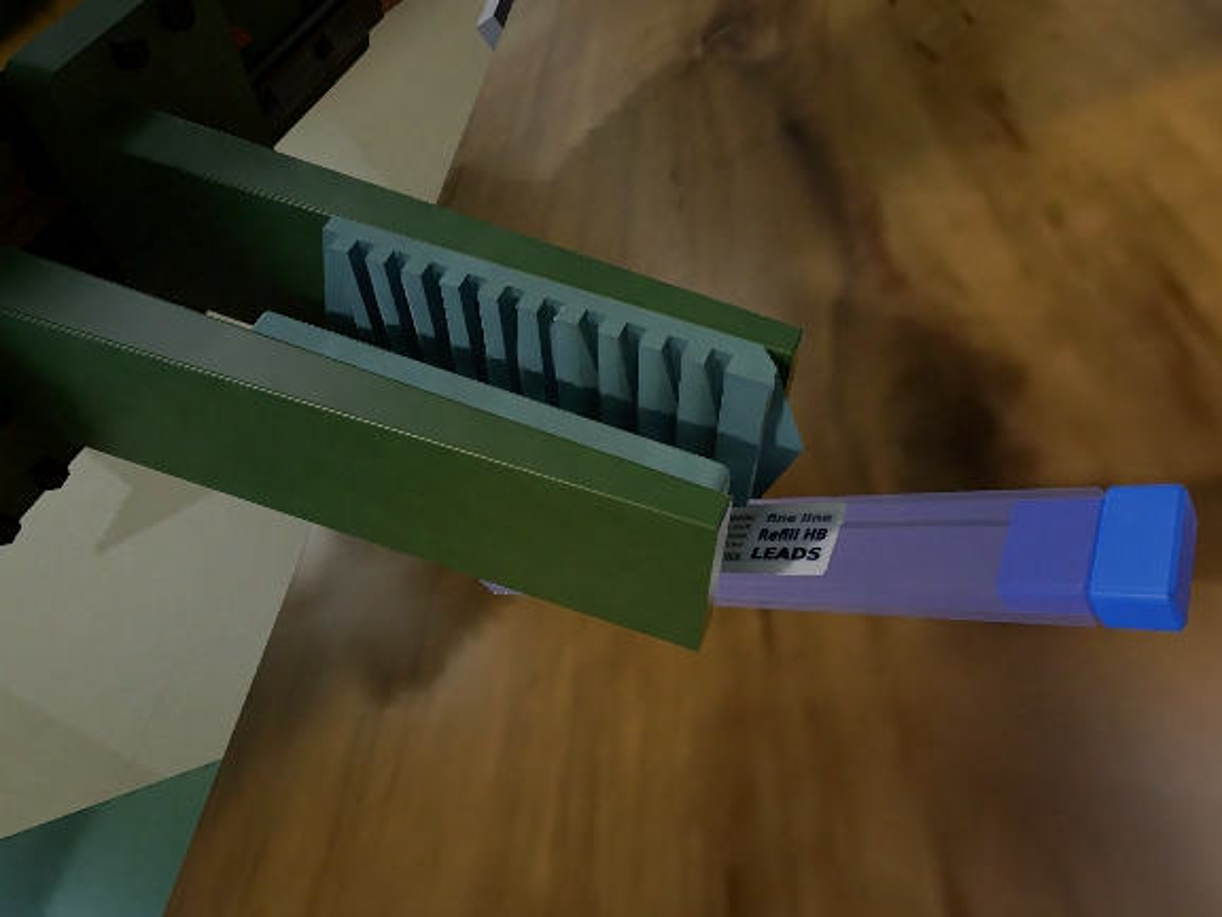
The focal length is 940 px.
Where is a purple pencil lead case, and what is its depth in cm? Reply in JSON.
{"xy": [974, 576], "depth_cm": 7.6}
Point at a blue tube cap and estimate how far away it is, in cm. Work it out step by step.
Location: (1136, 533)
Edges: (1134, 628), (1148, 486)
Size in the image = sqrt((1148 - 1134)**2 + (628 - 486)**2) = 143 px
Physical size ~ 1.1 cm
Distance = focal length * physical size / size in the image = 940 * 1.1 / 143 = 7.2 cm
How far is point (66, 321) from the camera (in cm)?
8.5
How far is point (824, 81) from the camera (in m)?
0.23
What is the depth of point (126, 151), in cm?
9.8
